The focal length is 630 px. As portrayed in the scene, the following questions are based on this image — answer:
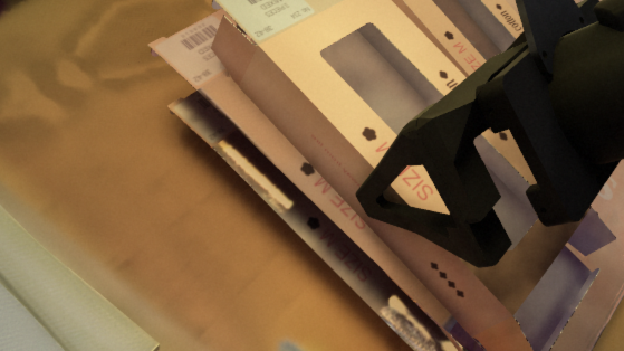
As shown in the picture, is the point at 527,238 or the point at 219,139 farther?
the point at 219,139

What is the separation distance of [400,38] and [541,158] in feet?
0.455

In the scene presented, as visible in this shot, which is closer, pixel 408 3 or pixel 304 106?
pixel 304 106

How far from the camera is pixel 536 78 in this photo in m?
0.244

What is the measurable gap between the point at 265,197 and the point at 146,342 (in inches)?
3.69

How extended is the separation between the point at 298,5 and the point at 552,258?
18.3 cm

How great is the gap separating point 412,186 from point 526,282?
0.071 metres

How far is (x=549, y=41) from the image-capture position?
0.249 meters

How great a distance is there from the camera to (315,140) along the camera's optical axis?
0.316 m

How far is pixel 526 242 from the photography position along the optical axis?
309 mm

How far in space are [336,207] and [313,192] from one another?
1.4 cm

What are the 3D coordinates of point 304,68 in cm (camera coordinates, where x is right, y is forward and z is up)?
(-0.4, 31.2, 5.2)

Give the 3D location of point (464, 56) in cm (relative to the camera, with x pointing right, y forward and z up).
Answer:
(10.7, 44.1, 8.3)

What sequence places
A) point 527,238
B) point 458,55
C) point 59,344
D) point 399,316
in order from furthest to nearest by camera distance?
point 458,55 → point 399,316 → point 527,238 → point 59,344

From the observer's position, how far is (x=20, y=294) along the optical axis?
11.58 inches

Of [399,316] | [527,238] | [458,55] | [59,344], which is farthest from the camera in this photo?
[458,55]

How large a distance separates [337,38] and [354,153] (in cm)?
6.8

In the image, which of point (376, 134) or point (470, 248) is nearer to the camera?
point (470, 248)

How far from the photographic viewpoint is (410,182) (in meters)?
0.301

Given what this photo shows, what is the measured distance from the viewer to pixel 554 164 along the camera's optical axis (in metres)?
0.239

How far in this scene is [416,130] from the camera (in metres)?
0.237

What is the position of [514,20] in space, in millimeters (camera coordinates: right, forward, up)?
(156, 485, 120)

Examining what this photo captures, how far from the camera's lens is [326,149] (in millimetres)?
313
